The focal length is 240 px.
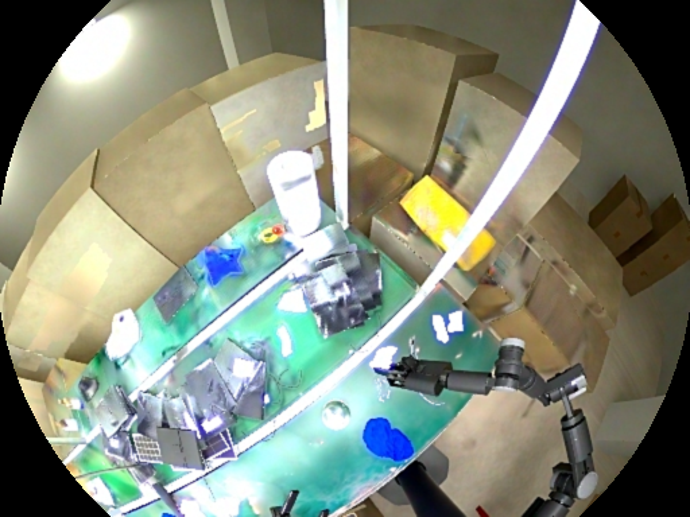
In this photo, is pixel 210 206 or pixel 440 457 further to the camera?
pixel 210 206

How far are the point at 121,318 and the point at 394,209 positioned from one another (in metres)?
1.53

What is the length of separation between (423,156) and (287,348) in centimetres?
135.8

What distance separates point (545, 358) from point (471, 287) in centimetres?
96.7

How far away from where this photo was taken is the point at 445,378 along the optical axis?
0.43 metres

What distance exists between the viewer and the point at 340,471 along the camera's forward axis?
1.936 feet

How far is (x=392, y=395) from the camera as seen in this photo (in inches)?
28.27

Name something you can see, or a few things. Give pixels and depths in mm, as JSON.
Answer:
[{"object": "white flat scrap", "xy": [386, 358], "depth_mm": 590}, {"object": "blue cloth", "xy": [376, 443], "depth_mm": 624}, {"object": "labelled panel", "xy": [239, 361], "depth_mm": 745}, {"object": "grey panel", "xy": [169, 440], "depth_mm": 554}]

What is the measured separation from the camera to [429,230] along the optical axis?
115.8 cm

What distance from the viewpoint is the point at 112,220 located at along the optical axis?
1.02 metres

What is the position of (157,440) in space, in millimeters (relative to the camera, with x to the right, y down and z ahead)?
(-763, 741, 554)

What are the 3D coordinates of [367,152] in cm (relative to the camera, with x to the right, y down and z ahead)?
(14.6, -69.5, 147.1)

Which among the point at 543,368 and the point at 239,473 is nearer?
the point at 239,473

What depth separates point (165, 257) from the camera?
157.8cm

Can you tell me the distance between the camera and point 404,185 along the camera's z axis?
1389 millimetres

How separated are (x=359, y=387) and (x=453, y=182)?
113.1cm

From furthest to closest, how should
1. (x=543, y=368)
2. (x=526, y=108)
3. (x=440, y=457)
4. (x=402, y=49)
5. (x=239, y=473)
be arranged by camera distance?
(x=543, y=368) > (x=440, y=457) > (x=402, y=49) > (x=526, y=108) > (x=239, y=473)

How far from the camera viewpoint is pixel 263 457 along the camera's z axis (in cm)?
60.7
